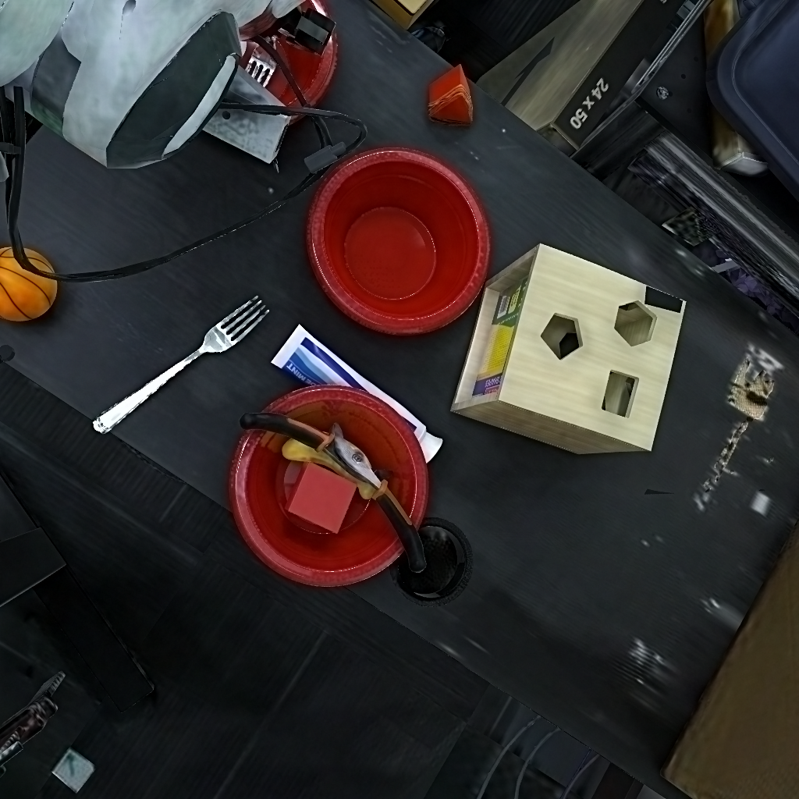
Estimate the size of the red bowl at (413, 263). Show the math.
Actual span ≈ 17.7 cm
Edges: (355, 155), (441, 326)
Apparent span = sqrt((441 - 355)^2 + (326 - 155)^2) = 191 px
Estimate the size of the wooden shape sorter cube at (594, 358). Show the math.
Actual span ≈ 19.8 cm
Edges: (474, 325), (668, 379)
Apparent span = sqrt((668 - 474)^2 + (379 - 325)^2) = 201 px
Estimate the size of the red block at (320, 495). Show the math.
Actual span ≈ 4.7 cm
Edges: (309, 521), (332, 472)
Apparent span = sqrt((332 - 309)^2 + (521 - 472)^2) = 54 px
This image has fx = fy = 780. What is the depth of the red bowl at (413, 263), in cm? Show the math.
Depth = focal length * actual span / apparent span = 780 * 17.7 / 191 = 72.3 cm
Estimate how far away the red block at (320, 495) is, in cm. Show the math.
Depth = focal length * actual span / apparent span = 780 * 4.7 / 54 = 67.9 cm
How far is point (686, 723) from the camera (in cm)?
79.2
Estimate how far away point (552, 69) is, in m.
1.100
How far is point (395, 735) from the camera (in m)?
1.442
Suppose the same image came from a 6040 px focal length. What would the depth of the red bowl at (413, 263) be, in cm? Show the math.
Depth = focal length * actual span / apparent span = 6040 * 17.7 / 191 = 559.7 cm
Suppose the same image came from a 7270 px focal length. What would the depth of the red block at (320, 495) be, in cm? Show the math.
Depth = focal length * actual span / apparent span = 7270 * 4.7 / 54 = 632.8 cm
